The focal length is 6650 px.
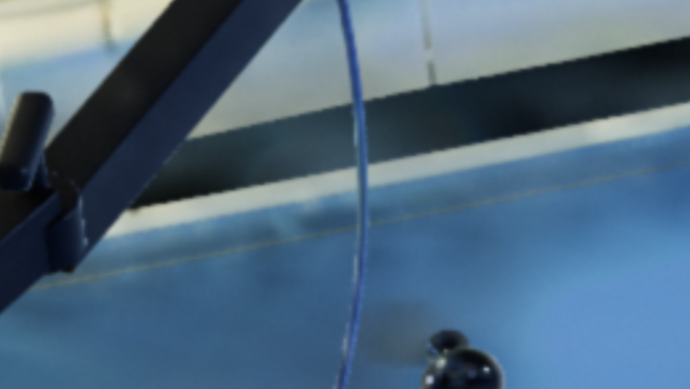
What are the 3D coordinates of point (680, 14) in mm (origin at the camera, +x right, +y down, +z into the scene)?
(122, -65, 2420)

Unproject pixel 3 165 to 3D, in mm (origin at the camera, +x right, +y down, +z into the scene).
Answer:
(-92, -8, 1798)

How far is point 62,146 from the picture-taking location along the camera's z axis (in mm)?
1846

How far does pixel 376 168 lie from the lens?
7.840 ft

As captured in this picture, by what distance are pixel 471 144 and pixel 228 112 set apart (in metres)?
0.110

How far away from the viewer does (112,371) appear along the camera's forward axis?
2402 mm

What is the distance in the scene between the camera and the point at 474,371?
2.396 metres

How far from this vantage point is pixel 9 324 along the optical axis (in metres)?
2.380

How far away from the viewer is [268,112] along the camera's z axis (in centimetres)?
241.2

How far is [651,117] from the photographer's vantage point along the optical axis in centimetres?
239.7

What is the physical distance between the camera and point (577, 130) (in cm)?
239.5

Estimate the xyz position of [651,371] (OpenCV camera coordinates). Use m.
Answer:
(0.113, 0.065, 2.451)

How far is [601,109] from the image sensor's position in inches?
97.64
